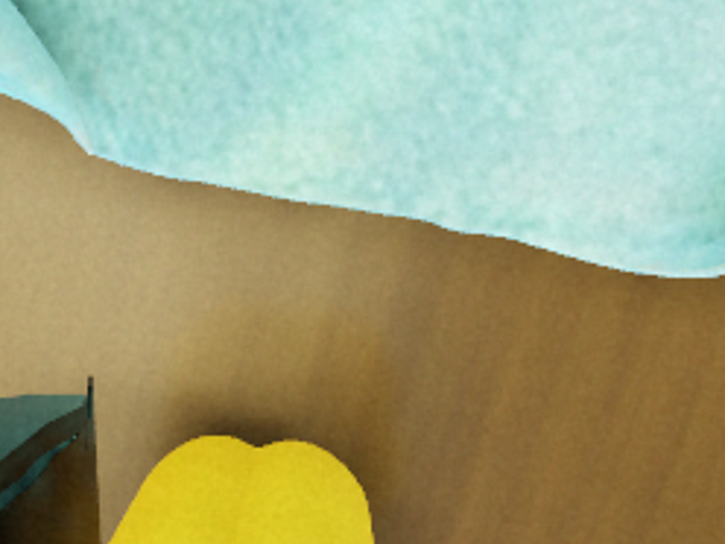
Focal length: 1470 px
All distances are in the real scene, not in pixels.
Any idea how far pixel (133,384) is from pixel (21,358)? A straight line from pixel (133,384) to pixel (21,358) would be 0.7 in long.
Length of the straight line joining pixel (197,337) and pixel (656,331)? Measured point to point, pixel (197,337) and pixel (656,331) are 2.8 in apart.
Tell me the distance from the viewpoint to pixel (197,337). The distance from the camera to pixel (197,337) comes out to 9.2 in.
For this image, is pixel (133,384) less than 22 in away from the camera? yes
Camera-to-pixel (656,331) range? The image puts pixel (656,331) at a depth of 9.1 in.
